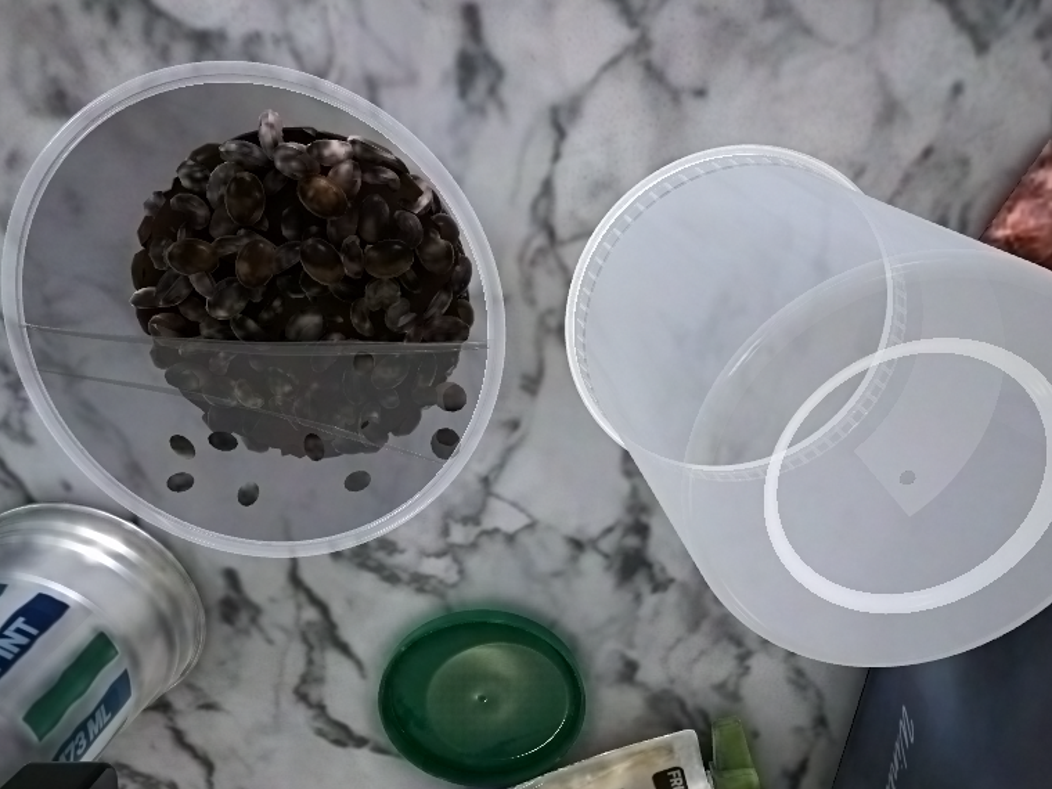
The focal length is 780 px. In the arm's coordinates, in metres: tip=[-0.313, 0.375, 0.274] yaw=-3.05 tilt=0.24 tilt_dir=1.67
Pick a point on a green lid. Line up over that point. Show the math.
Green lid: at (511, 730)
Going straight down, the gripper lands at: (546, 331)
Gap right in the image ≈ -0.013 m
Gap up in the image ≈ -0.175 m
Image right, in the arm's axes = (cos(yaw), sin(yaw)) = (cos(-3.05), sin(-3.05)) = (-0.996, -0.091)
Image up, in the arm's axes = (-sin(yaw), cos(yaw)) = (0.091, -0.996)
Move = gap right × image right + gap up × image up = -0.013 × (-0.996, -0.091) + (-0.175) × (0.091, -0.996) = (-0.003, 0.175) m
Target = tip + move = (-0.313, 0.375) + (-0.003, 0.175) = (-0.316, 0.550) m
Length of the move = √((-0.003)² + 0.175²) = 0.175 m
Already lined up (within 0.02 m)? 0.175 ≥ 0.02, so no
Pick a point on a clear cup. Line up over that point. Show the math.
Clear cup: at (958, 392)
Going straight down, the gripper lands at: (546, 331)
Gap right in the image ≈ 0.072 m
Gap up in the image ≈ 0.020 m (as if seen from straight overhead; perspective puts the point's pixel below the landing spot)
Image right, in the arm's axes = (cos(yaw), sin(yaw)) = (cos(-3.05), sin(-3.05)) = (-0.996, -0.091)
Image up, in the arm's axes = (-sin(yaw), cos(yaw)) = (0.091, -0.996)
Move = gap right × image right + gap up × image up = 0.072 × (-0.996, -0.091) + 0.020 × (0.091, -0.996) = (-0.070, -0.026) m
Target = tip + move = (-0.313, 0.375) + (-0.070, -0.026) = (-0.383, 0.349) m
Length of the move = √((-0.070)² + (-0.026)²) = 0.075 m
Already lined up (within 0.02 m)? 0.075 ≥ 0.02, so no
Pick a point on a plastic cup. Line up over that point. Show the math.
Plastic cup: at (284, 395)
Going straight down, the gripper lands at: (546, 331)
Gap right in the image ≈ -0.057 m
Gap up in the image ≈ 0.014 m (as if seen from straight overhead; perspective puts the point's pixel below the landing spot)
Image right, in the arm's axes = (cos(yaw), sin(yaw)) = (cos(-3.05), sin(-3.05)) = (-0.996, -0.091)
Image up, in the arm's axes = (-sin(yaw), cos(yaw)) = (0.091, -0.996)
Move = gap right × image right + gap up × image up = -0.057 × (-0.996, -0.091) + 0.014 × (0.091, -0.996) = (0.058, -0.009) m
Target = tip + move = (-0.313, 0.375) + (0.058, -0.009) = (-0.255, 0.366) m
Length of the move = √(0.058² + (-0.009)²) = 0.059 m
Already lined up (within 0.02 m)? 0.059 ≥ 0.02, so no
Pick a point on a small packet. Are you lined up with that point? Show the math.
Small packet: at (634, 784)
Going straight down, the gripper lands at: (546, 331)
Gap right in the image ≈ 0.039 m
Gap up in the image ≈ -0.188 m
Image right, in the arm's axes = (cos(yaw), sin(yaw)) = (cos(-3.05), sin(-3.05)) = (-0.996, -0.091)
Image up, in the arm's axes = (-sin(yaw), cos(yaw)) = (0.091, -0.996)
Move = gap right × image right + gap up × image up = 0.039 × (-0.996, -0.091) + (-0.188) × (0.091, -0.996) = (-0.056, 0.184) m
Target = tip + move = (-0.313, 0.375) + (-0.056, 0.184) = (-0.369, 0.559) m
Length of the move = √((-0.056)² + 0.184²) = 0.192 m
Lined up (within 0.02 m)? 0.192 ≥ 0.02, so no
